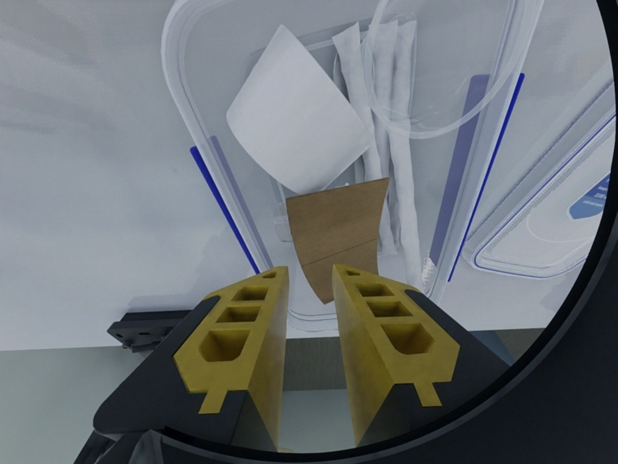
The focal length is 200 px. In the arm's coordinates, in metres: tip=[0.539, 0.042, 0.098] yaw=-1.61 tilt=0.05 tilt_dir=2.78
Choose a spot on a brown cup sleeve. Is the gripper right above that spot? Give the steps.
Brown cup sleeve: at (316, 232)
Where the gripper would land: (309, 241)
Gap right in the image ≈ 0.005 m
Gap up in the image ≈ 0.006 m
Image right, in the arm's axes = (cos(yaw), sin(yaw)) = (cos(-1.61), sin(-1.61)) = (-0.039, -0.999)
Image up, in the arm's axes = (-sin(yaw), cos(yaw)) = (0.999, -0.039)
Move = gap right * image right + gap up * image up = 0.005 * (-0.039, -0.999) + 0.006 * (0.999, -0.039) = (0.006, -0.005) m
Target = tip + move = (0.539, 0.042) + (0.006, -0.005) = (0.545, 0.037) m
Distance to move = sqrt(0.006^2 + (-0.005)^2) = 0.008 m
Lined up (within 0.02 m)? 0.008 < 0.02, so yes
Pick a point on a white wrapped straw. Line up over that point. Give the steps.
White wrapped straw: at (405, 219)
Where the gripper would land: (309, 241)
Gap right in the image ≈ 0.065 m
Gap up in the image ≈ 0.004 m
Image right, in the arm's axes = (cos(yaw), sin(yaw)) = (cos(-1.61), sin(-1.61)) = (-0.039, -0.999)
Image up, in the arm's axes = (-sin(yaw), cos(yaw)) = (0.999, -0.039)
Move = gap right * image right + gap up * image up = 0.065 * (-0.039, -0.999) + 0.004 * (0.999, -0.039) = (0.001, -0.065) m
Target = tip + move = (0.539, 0.042) + (0.001, -0.065) = (0.540, -0.023) m
Distance to move = sqrt(0.001^2 + (-0.065)^2) = 0.065 m
Lined up before moving (within 0.02 m)? 0.065 >= 0.02, so no
